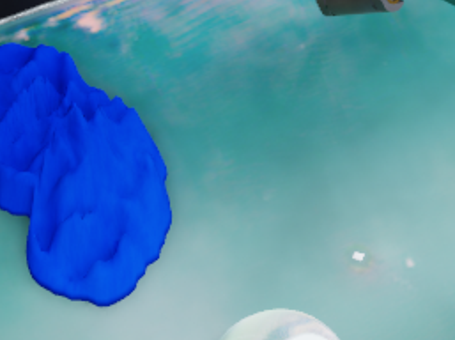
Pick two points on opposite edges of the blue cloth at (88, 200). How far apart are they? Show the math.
Real size ≈ 20.7 cm
Endpoints: (12, 42), (132, 290)
Size in the image = √((132 - 12)² + (290 - 42)²) = 276 px
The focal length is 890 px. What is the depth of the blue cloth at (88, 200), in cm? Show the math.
Depth = focal length × real size / size in the image = 890 × 20.7 / 276 = 66.8 cm
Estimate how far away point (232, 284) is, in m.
0.632
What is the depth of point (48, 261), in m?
0.608
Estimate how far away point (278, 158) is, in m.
0.669
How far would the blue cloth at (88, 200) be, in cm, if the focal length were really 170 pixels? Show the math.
Depth = focal length × real size / size in the image = 170 × 20.7 / 276 = 12.8 cm
